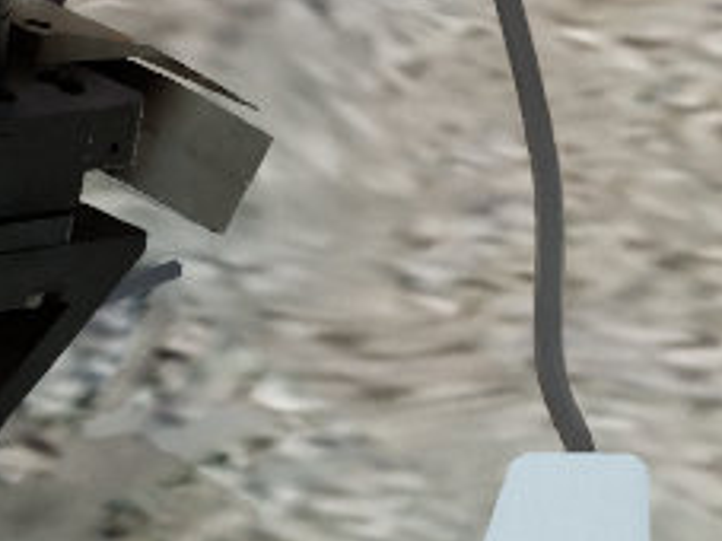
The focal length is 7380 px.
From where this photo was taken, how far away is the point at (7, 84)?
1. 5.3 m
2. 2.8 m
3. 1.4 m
3

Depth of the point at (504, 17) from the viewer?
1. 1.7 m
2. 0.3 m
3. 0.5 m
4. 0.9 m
1

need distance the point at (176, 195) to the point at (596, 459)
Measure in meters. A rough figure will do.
0.1 m

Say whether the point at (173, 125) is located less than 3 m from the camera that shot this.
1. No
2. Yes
2

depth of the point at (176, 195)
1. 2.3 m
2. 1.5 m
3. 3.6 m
2

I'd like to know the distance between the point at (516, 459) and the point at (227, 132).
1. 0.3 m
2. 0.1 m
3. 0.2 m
2

